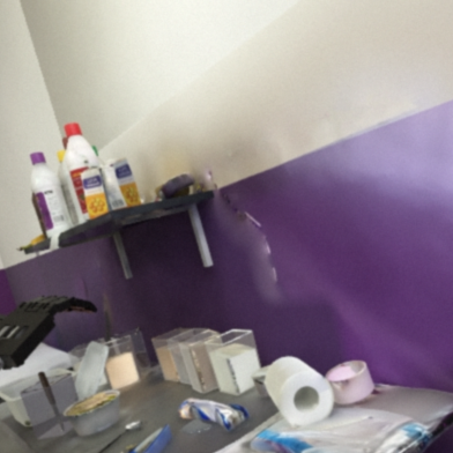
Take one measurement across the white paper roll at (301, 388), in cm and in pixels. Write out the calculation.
Physical size ≈ 9.5 cm
Opposite edges: (276, 405), (322, 376)
Apparent size = √((322 - 276)² + (405 - 376)²) = 54 px
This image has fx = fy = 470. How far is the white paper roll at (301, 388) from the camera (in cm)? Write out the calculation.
Distance from the camera = focal length · physical size / apparent size = 470 · 9.5 / 54 = 82.7 cm
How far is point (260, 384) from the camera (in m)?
1.078
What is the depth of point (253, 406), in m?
1.054
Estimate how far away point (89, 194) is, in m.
1.146
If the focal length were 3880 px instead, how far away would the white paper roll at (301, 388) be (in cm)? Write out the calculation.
Distance from the camera = focal length · physical size / apparent size = 3880 · 9.5 / 54 = 682.6 cm
